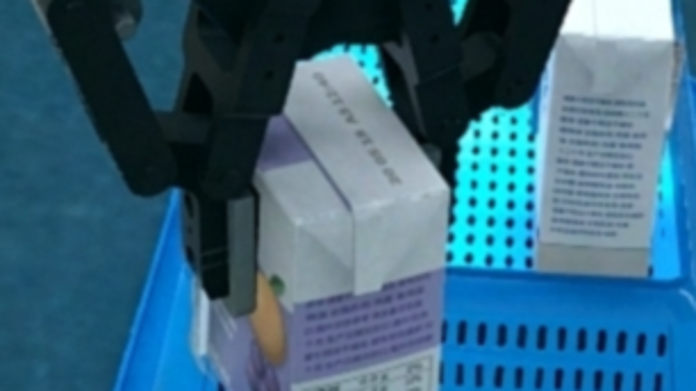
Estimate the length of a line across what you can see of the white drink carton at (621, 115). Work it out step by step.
Actual size ≈ 4.8 cm
Opposite edges: (540, 102), (670, 124)
Size in pixels = √((670 − 540)² + (124 − 102)²) = 132 px
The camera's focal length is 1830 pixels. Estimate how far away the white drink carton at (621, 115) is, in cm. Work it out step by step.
Depth = focal length × actual size ÷ size in pixels = 1830 × 4.8 ÷ 132 = 66.5 cm
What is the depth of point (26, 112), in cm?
93.9
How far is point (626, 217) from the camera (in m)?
0.67
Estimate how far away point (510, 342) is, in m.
0.68
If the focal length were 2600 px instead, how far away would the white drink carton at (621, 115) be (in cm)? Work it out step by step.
Depth = focal length × actual size ÷ size in pixels = 2600 × 4.8 ÷ 132 = 94.5 cm
